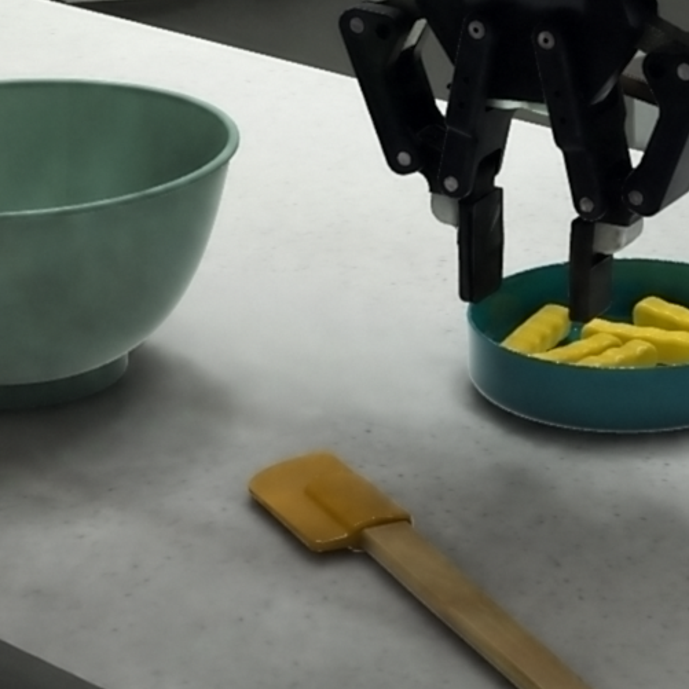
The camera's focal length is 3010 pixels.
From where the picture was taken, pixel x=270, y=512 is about ninety-nine centimetres away.
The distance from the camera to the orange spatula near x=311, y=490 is ninety-nine centimetres.
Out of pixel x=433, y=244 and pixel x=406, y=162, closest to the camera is pixel x=406, y=162.
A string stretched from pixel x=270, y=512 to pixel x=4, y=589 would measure ten centimetres.
